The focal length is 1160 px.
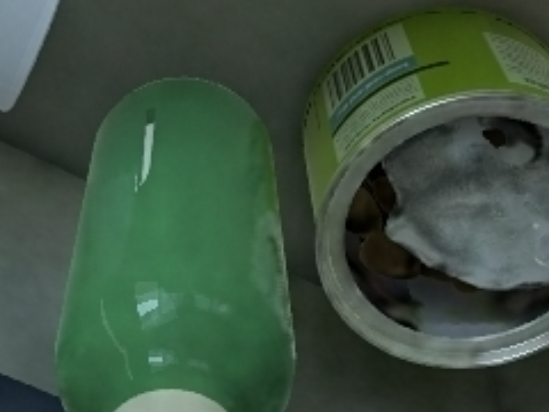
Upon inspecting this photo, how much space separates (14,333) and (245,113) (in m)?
0.080

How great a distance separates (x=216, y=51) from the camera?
1.123 ft

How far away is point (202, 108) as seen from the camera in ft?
0.926

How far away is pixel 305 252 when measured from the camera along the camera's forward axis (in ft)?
1.247

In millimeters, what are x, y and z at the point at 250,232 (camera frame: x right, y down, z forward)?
(-5, 5, 241)

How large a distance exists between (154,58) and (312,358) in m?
0.101

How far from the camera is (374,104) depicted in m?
0.305

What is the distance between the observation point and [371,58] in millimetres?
326

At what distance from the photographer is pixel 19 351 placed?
0.931 feet

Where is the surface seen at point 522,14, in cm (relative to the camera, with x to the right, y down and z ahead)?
(7.2, -5.6, 34.1)

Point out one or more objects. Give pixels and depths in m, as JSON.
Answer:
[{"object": "green bottle", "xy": [188, 314], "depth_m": 0.213}]

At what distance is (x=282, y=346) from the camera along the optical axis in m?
0.223

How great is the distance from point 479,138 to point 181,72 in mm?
91

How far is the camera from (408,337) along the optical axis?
32.6 centimetres
